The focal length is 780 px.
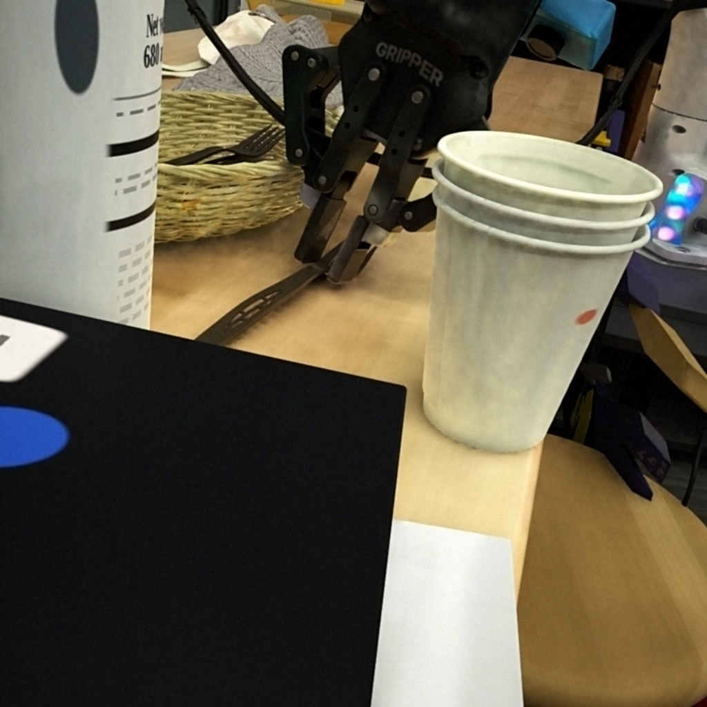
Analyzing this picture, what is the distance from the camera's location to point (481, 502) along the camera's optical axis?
0.278 meters

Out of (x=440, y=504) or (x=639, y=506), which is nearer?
(x=440, y=504)

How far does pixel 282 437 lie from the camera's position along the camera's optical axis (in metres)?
0.198

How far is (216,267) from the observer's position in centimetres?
42.2

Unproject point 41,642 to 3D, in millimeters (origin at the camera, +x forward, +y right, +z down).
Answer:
(136, -54, 50)

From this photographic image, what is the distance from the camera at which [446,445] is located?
1.004 feet

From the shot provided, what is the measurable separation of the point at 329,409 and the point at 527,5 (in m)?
0.240

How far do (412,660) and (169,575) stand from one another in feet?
0.227

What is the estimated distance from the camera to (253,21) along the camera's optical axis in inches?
38.98

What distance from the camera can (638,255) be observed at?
33.96 inches

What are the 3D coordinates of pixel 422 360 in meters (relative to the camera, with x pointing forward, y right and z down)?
(0.364, 0.032, 0.003)

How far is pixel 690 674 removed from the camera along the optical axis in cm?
47.1

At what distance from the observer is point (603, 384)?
69.5 cm

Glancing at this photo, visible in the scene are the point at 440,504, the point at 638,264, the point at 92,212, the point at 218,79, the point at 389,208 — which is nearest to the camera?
the point at 92,212

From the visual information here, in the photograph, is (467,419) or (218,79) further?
(218,79)

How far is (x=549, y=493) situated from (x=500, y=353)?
36.1 cm

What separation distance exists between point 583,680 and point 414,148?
316 mm
